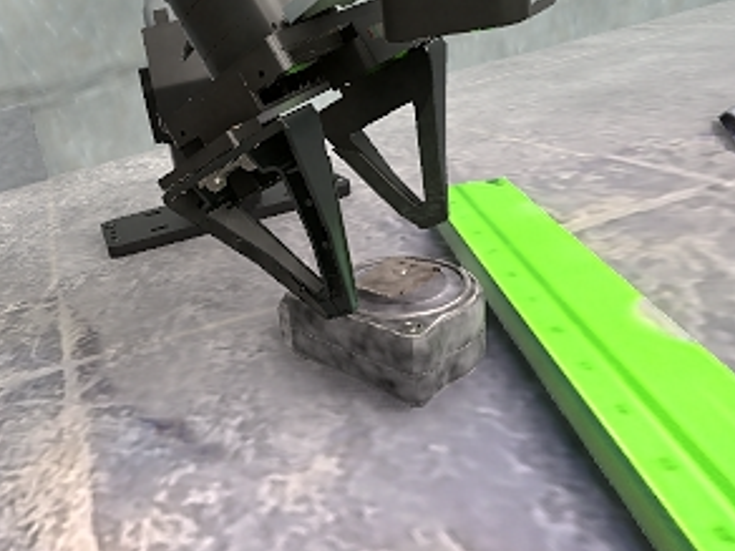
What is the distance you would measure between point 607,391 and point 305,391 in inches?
4.26

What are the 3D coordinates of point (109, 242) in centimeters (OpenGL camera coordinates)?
(-20.1, 2.6, -44.6)

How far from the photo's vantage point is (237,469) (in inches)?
9.55

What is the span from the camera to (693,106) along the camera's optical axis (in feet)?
2.057

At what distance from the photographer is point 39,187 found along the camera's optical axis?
0.662m

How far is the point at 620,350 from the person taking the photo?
280 millimetres

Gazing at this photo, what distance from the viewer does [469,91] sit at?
796mm

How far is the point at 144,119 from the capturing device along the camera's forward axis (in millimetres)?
736

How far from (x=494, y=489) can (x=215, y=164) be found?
0.144 metres

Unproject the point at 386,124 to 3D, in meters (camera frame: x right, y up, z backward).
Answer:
(0.002, 0.162, -0.711)

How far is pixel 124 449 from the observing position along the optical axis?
25.1 cm

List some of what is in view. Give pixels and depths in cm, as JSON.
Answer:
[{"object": "tape measure", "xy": [419, 300], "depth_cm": 28.1}]

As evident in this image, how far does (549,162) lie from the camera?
1.774 feet
